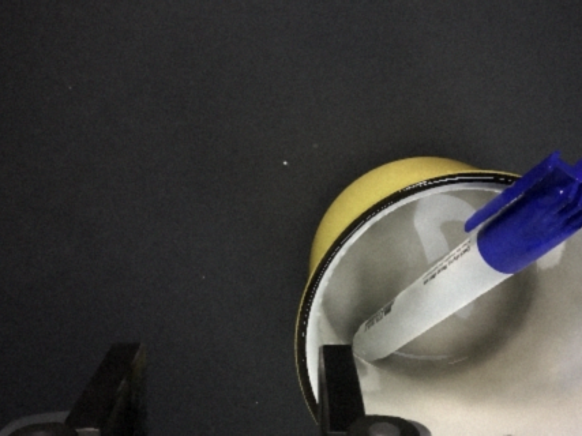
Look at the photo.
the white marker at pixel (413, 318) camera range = 23.8 cm
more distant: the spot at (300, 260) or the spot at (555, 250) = the spot at (300, 260)
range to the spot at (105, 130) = 28.1 cm
